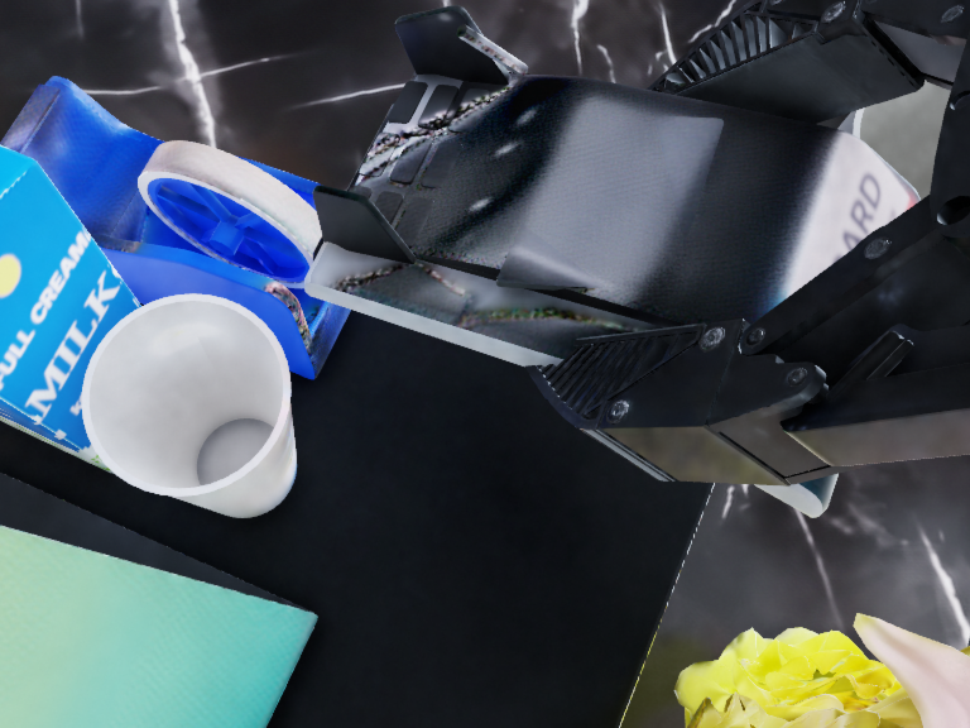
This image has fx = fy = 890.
* **the cup physical width:** 7 centimeters.
